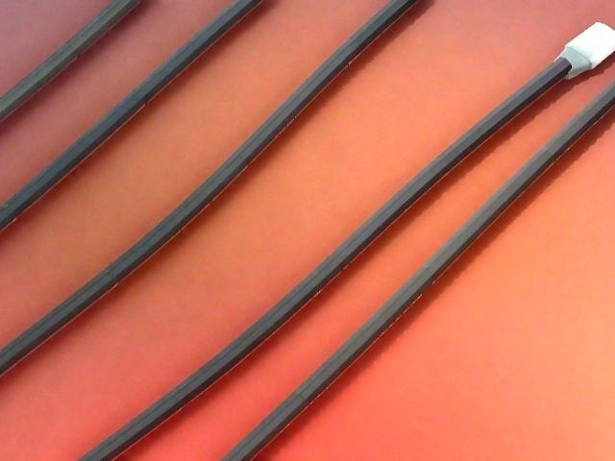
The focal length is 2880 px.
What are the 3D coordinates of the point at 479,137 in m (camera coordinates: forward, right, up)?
(0.622, 0.037, 0.020)

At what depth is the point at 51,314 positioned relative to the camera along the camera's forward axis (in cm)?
59.2

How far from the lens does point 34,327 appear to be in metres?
0.59

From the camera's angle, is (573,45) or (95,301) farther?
(573,45)

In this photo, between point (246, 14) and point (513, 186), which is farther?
point (246, 14)

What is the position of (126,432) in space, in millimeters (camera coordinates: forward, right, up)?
(571, -36, -40)

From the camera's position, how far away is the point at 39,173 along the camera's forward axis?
0.62 m

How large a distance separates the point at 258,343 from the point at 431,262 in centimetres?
4.1

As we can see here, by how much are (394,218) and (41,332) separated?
79mm

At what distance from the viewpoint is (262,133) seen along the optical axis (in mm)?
623

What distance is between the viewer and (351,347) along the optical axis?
58.4 centimetres

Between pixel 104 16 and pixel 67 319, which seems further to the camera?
pixel 104 16

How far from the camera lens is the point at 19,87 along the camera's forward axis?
0.63 metres

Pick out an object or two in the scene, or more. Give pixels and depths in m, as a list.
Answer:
- dark grey wire (233, 353): 0.584 m
- white cable plug (595, 49): 0.639 m

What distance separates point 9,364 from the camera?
1.920 ft

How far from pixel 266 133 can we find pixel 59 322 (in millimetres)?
67

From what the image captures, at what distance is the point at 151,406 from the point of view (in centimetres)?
57.6

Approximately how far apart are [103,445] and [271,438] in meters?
0.03
